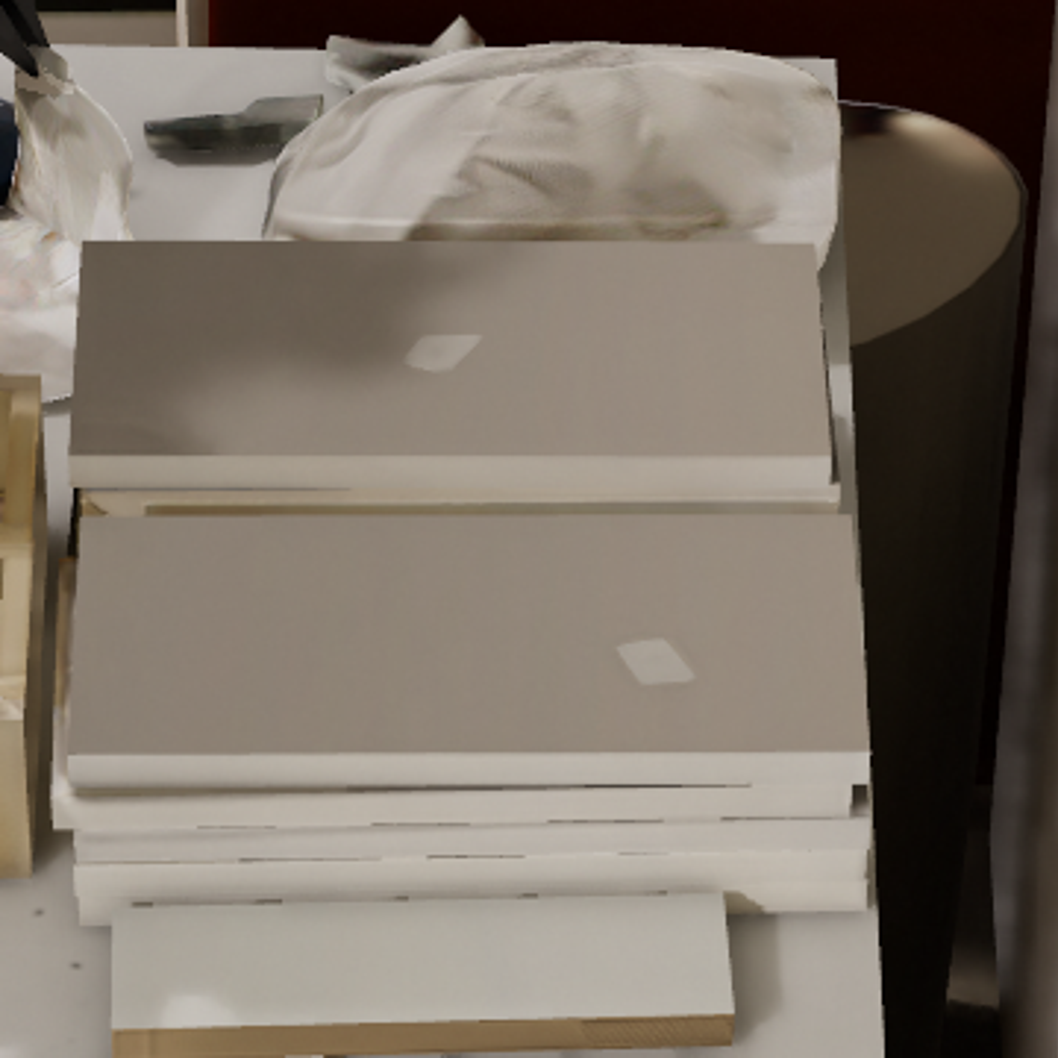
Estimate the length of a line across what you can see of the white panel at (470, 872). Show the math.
True span ≈ 32.3 cm
Edge pixels: (74, 872), (866, 872)
Span in the image = 866 − 74 = 792 px
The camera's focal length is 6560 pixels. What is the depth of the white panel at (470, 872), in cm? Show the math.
Depth = focal length × true span / span in the image = 6560 × 32.3 / 792 = 267.5 cm
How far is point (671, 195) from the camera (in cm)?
299.4
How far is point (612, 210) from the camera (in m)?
2.984
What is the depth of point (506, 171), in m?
2.976
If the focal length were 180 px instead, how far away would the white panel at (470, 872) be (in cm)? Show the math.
Depth = focal length × true span / span in the image = 180 × 32.3 / 792 = 7.3 cm
